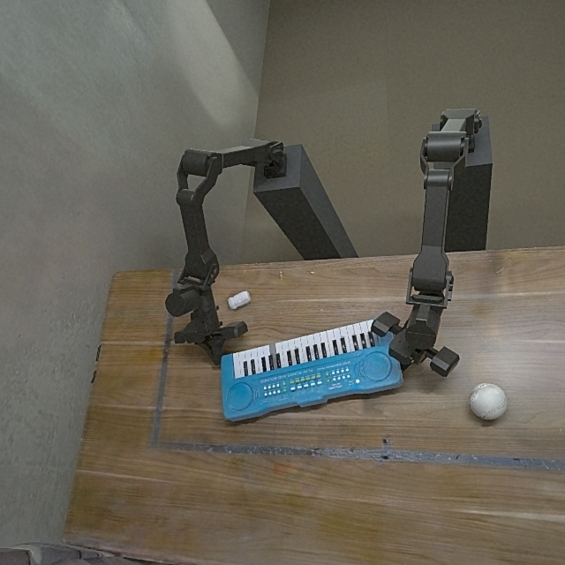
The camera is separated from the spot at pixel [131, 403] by 1.4 m.
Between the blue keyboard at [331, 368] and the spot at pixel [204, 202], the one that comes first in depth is the blue keyboard at [331, 368].
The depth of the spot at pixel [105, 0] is 1.5 m.
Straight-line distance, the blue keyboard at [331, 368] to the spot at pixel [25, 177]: 0.9 m.
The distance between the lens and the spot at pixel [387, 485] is 1.1 m.
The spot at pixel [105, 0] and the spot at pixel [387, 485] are 1.6 m apart.
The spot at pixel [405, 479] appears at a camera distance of 1.1 m.
